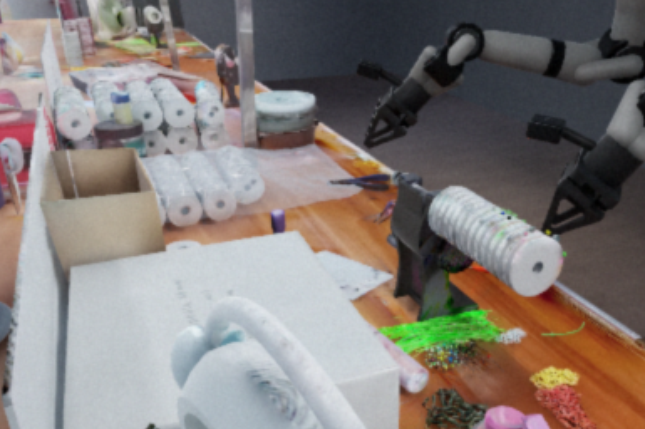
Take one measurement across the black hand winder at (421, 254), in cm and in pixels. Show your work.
Physical size ≈ 17.9 cm
Edge pixels: (397, 178), (441, 316)
Size in pixels = √((441 − 397)² + (316 − 178)²) = 145 px
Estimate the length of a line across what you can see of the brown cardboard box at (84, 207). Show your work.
Physical size ≈ 11.9 cm
Edge pixels: (45, 221), (152, 185)
Size in pixels = √((152 − 45)² + (221 − 185)²) = 113 px
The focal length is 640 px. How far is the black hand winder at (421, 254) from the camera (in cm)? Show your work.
Distance from the camera = focal length × physical size / size in pixels = 640 × 17.9 / 145 = 79.0 cm
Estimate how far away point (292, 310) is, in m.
0.593
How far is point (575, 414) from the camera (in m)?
0.622
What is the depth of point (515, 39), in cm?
110.5
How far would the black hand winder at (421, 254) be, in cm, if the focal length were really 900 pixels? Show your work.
Distance from the camera = focal length × physical size / size in pixels = 900 × 17.9 / 145 = 111.1 cm
